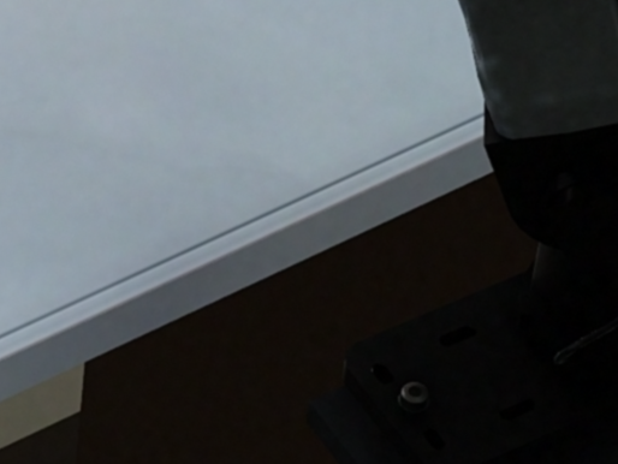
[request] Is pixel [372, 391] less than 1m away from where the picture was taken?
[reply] no
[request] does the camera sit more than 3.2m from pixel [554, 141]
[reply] no
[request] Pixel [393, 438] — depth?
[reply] 1.81m
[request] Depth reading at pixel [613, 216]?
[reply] 1.74m
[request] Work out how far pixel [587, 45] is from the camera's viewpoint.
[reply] 1.71m
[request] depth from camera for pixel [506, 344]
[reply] 1.84m
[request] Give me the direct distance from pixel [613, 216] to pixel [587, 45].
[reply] 0.07m
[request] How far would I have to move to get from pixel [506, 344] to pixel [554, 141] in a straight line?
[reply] 0.13m
